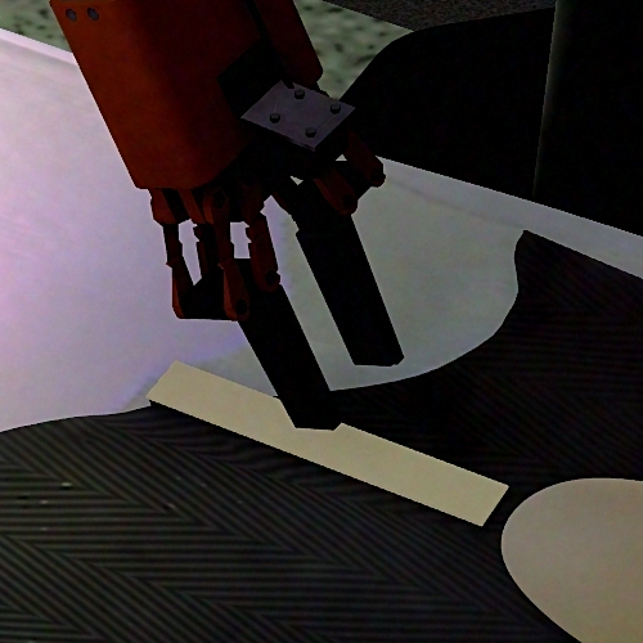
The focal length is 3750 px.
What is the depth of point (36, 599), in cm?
140.8
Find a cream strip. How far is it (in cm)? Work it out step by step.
Pixel: (201, 403)
Edges: (160, 378), (496, 506)
Span in the image = √((496 − 160)² + (506 − 378)²) = 360 px
Physical span ≈ 14.6 cm
Distance = focal length × physical span ÷ span in the image = 3750 × 14.6 ÷ 360 = 152.1 cm
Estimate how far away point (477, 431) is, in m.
1.483
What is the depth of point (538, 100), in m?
2.203
